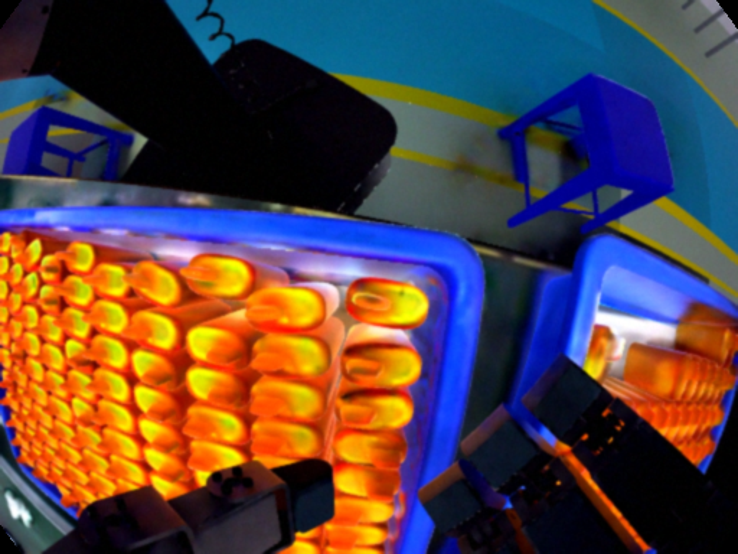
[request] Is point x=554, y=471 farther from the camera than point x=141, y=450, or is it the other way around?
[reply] Point x=141, y=450
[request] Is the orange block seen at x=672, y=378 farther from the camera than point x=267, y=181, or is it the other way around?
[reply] Point x=267, y=181
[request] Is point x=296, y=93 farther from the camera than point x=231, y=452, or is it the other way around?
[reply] Point x=296, y=93
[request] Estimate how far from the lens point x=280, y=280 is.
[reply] 7.6 in
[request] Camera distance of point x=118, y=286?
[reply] 5.7 in
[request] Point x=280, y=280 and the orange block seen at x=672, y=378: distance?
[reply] 12.7 in
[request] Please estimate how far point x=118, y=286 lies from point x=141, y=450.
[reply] 4.5 in
